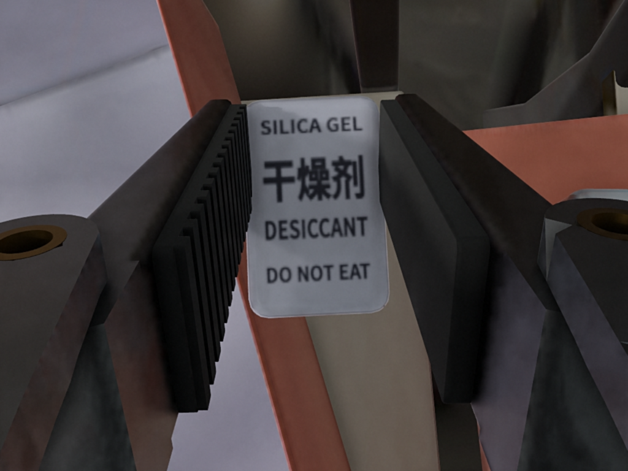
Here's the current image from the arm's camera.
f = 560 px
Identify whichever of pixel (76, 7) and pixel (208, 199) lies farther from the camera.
Pixel (76, 7) is the more distant one.
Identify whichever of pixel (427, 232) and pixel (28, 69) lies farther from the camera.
Pixel (28, 69) is the more distant one.
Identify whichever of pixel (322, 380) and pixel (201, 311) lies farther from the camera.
Pixel (322, 380) is the more distant one.
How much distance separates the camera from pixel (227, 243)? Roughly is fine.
Around 8cm.
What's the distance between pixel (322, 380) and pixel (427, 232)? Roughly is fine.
Roughly 22cm in a straight line.
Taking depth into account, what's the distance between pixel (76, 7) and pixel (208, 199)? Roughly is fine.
25cm
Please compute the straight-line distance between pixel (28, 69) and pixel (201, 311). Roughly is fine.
About 30cm apart.
